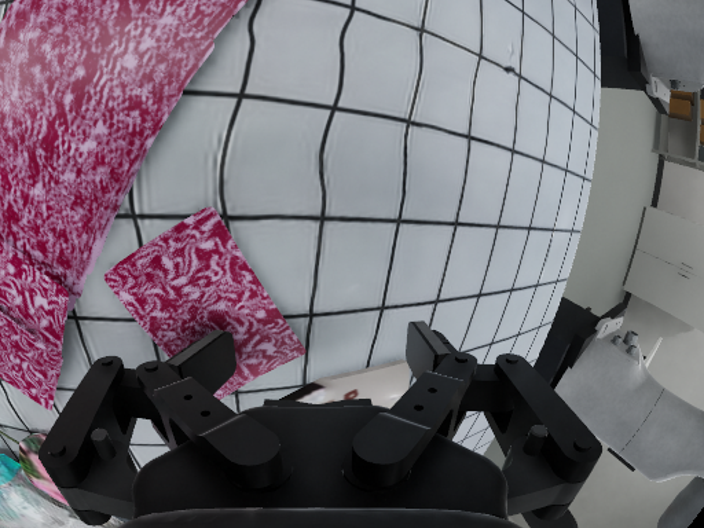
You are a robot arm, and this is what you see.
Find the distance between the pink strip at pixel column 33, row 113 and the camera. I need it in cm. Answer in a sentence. The depth of the pink strip at pixel column 33, row 113 is 6.2cm.
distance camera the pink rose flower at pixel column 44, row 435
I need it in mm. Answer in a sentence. The pink rose flower at pixel column 44, row 435 has a depth from the camera of 110mm.
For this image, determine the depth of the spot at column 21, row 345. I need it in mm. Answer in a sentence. The camera is separated from the spot at column 21, row 345 by 87mm.
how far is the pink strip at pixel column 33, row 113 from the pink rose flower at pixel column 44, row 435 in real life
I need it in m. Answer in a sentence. The vector from the pink rose flower at pixel column 44, row 435 to the pink strip at pixel column 33, row 113 has a length of 0.193m.
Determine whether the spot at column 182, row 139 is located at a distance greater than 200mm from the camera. No.
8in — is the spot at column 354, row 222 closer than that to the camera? Yes.
